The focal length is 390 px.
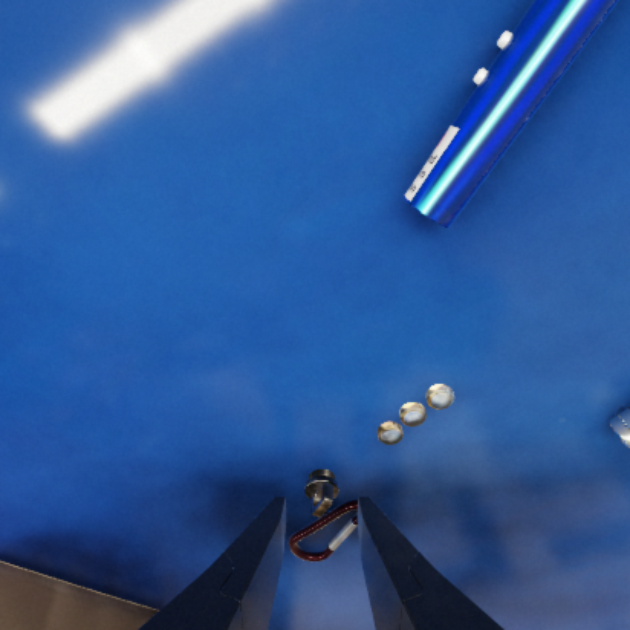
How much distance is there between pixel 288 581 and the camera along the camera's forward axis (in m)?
0.187

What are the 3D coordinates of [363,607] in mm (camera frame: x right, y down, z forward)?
(25, 152, 199)

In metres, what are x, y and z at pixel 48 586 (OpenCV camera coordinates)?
(-0.122, 0.125, 0.179)

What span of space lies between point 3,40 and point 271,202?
0.062 metres

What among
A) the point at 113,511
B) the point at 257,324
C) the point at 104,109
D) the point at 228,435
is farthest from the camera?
the point at 113,511

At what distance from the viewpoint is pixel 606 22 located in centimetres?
7.7

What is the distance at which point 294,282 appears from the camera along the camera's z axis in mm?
107

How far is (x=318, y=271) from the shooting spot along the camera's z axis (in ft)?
0.345

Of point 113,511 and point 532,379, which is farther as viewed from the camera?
point 113,511

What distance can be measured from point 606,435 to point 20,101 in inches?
7.72

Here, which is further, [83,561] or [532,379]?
[83,561]

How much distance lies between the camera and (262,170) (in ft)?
0.304

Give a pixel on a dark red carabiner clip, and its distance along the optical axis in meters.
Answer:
(332, 513), 0.155 meters

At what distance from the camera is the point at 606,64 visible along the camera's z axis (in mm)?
80

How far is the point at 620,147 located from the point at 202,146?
9.7 cm

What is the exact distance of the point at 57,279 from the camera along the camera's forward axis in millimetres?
108

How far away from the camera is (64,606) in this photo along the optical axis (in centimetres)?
17.7

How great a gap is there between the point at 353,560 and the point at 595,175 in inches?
6.95
